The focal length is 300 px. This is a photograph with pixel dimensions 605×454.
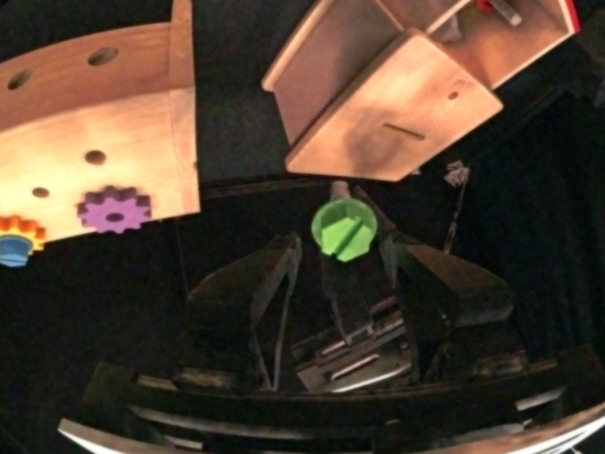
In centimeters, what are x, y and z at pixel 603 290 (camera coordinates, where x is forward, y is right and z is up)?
(31.6, 52.8, -10.5)

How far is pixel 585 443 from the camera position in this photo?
0.281m

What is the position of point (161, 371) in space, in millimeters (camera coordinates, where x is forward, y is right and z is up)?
(327, -188, -185)

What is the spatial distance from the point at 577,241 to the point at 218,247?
0.611 meters

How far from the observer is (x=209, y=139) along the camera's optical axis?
335mm

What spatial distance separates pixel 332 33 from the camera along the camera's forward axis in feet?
0.631

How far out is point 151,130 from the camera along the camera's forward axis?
0.126 meters

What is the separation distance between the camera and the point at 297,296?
0.420 m

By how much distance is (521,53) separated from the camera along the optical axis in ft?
0.547

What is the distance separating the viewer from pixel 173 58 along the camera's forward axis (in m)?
0.116

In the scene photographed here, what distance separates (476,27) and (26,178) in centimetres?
35.5

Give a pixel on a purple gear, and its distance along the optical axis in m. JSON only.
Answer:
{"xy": [103, 217], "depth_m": 0.164}

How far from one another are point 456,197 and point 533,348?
15.25 inches

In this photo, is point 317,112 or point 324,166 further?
point 324,166

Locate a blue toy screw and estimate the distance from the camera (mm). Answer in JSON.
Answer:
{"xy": [9, 253], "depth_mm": 130}

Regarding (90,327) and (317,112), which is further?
(90,327)

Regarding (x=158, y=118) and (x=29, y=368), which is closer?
(x=158, y=118)

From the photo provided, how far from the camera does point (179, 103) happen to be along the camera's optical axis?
0.117 m

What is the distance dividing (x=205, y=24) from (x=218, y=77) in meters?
0.063
